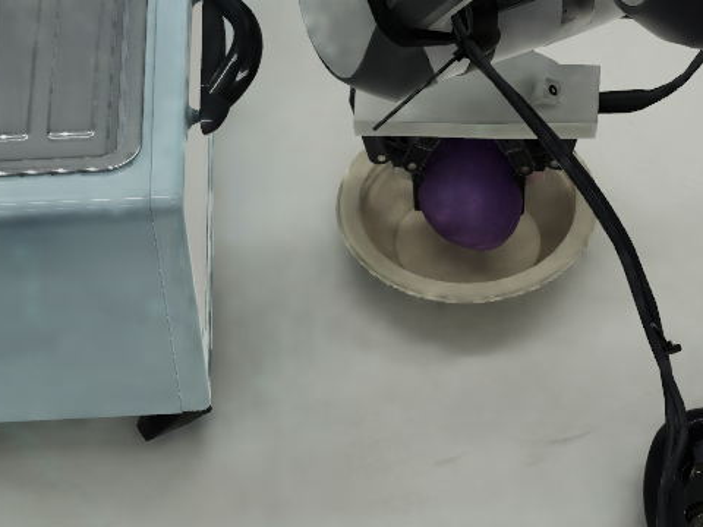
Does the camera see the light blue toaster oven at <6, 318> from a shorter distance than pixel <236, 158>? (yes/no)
Yes.

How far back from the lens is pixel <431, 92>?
1.33 m.

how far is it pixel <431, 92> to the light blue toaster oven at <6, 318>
0.26 m.

